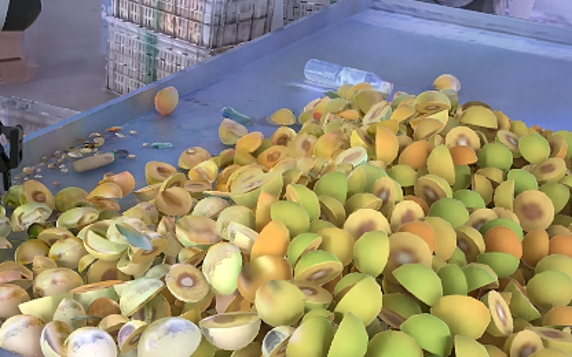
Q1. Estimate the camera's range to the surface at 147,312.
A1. 0.96 m

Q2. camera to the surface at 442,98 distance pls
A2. 1.42 m

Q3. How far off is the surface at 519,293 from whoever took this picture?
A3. 1.04 m

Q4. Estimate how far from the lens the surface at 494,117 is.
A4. 1.42 m

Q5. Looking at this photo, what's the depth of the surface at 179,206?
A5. 1.22 m

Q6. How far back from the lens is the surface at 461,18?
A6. 2.84 m

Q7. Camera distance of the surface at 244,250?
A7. 0.97 m

